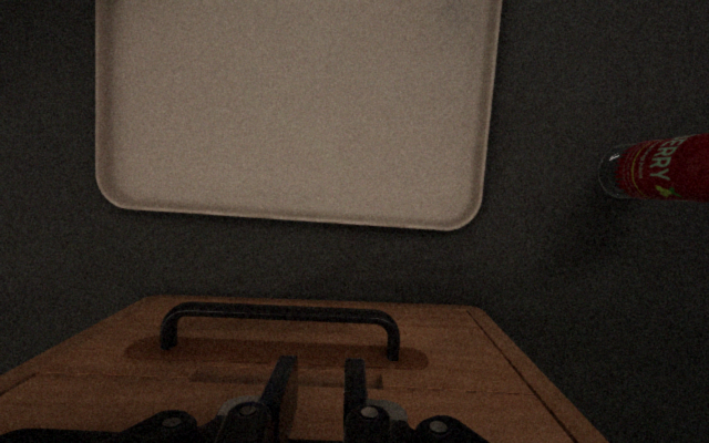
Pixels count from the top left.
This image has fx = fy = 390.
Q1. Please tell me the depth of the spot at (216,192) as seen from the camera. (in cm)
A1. 39.6

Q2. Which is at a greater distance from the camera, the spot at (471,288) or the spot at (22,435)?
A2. spot at (471,288)

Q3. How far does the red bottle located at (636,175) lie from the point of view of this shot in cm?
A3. 33.8

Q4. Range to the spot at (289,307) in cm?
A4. 27.5

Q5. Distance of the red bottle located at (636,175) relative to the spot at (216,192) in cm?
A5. 38.5

